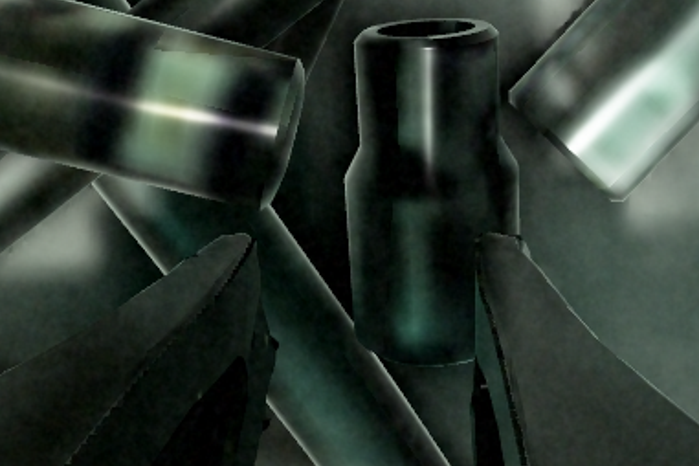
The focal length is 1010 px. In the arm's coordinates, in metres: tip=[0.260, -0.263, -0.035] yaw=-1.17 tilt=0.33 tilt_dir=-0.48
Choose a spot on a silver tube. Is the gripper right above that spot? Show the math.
Silver tube: at (677, 11)
Where the gripper would land: (352, 240)
Gap right in the image ≈ 0.038 m
Gap up in the image ≈ 0.027 m
Image right, in the arm's axes = (cos(yaw), sin(yaw)) = (cos(-1.17), sin(-1.17)) = (0.390, -0.921)
Image up, in the arm's axes = (-sin(yaw), cos(yaw)) = (0.921, 0.390)
Move = gap right × image right + gap up × image up = 0.038 × (0.390, -0.921) + 0.027 × (0.921, 0.390) = (0.040, -0.024) m
Target = tip + move = (0.260, -0.263) + (0.040, -0.024) = (0.300, -0.287) m
Length of the move = √(0.040² + (-0.024)²) = 0.047 m
Lined up (within 0.02 m)? 0.047 ≥ 0.02, so no
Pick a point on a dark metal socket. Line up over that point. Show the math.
Dark metal socket: at (424, 213)
Where the gripper would land: (352, 240)
Gap right in the image ≈ 0.007 m
Gap up in the image ≈ 0.007 m
Image right, in the arm's axes = (cos(yaw), sin(yaw)) = (cos(-1.17), sin(-1.17)) = (0.390, -0.921)
Image up, in the arm's axes = (-sin(yaw), cos(yaw)) = (0.921, 0.390)
Move = gap right × image right + gap up × image up = 0.007 × (0.390, -0.921) + 0.007 × (0.921, 0.390) = (0.009, -0.004) m
Target = tip + move = (0.260, -0.263) + (0.009, -0.004) = (0.269, -0.267) m
Length of the move = √(0.009² + (-0.004)²) = 0.010 m
Already lined up (within 0.02 m)? 0.010 < 0.02, so yes
